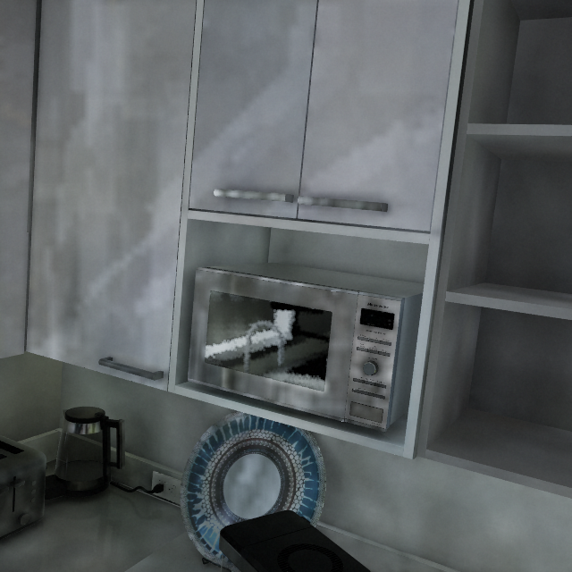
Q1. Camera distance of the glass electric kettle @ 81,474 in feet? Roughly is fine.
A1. Approx. 6 feet

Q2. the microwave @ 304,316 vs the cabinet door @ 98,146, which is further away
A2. The cabinet door

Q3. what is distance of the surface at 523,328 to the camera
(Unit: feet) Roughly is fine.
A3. Approx. 5 feet

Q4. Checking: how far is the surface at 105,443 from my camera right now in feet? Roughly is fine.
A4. Approx. 6 feet

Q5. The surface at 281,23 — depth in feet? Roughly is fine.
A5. Approx. 4 feet

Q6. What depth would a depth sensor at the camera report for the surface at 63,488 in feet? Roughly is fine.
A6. Approx. 6 feet

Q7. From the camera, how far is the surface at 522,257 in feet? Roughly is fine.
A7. Approx. 5 feet

